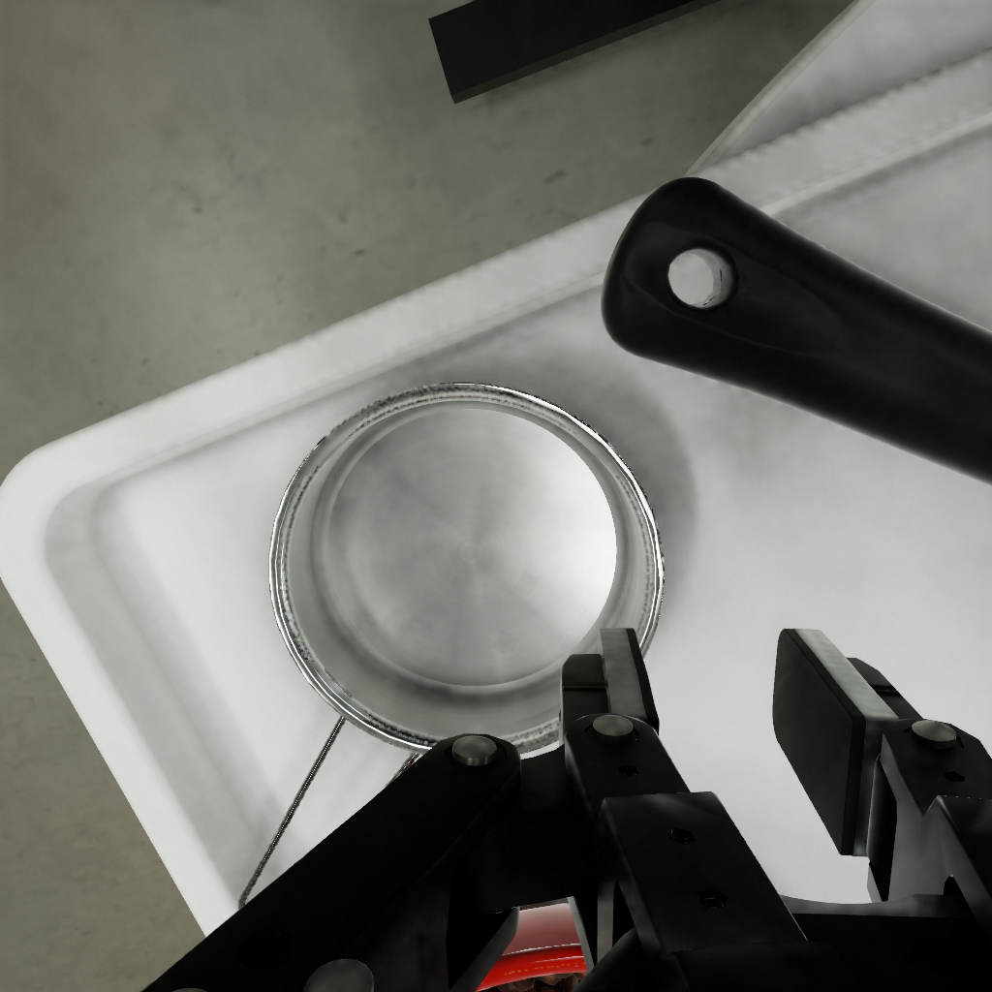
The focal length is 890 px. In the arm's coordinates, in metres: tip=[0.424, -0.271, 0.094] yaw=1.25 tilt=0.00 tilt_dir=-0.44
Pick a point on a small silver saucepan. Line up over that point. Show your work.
Small silver saucepan: pixel (508, 557)
Going straight down, the gripper lands at: (658, 580)
Offset right in the image ≈ -0.037 m
Offset up in the image ≈ -0.002 m
Image right, in the arm's axes = (cos(yaw), sin(yaw)) = (cos(1.25), sin(1.25)) = (0.315, 0.949)
Image up, in the arm's axes = (-sin(yaw), cos(yaw)) = (-0.949, 0.315)
Move = offset right · image right + offset up · image up = -0.037 · (0.315, 0.949) + (-0.002) · (-0.949, 0.315) = (-0.010, -0.036) m
Target = tip + move = (0.424, -0.271) + (-0.010, -0.036) = (0.414, -0.307) m
Distance to move = √((-0.010)² + (-0.036)²) = 0.037 m
Lined up before the move (within 0.02 m)? 0.037 ≥ 0.02, so no
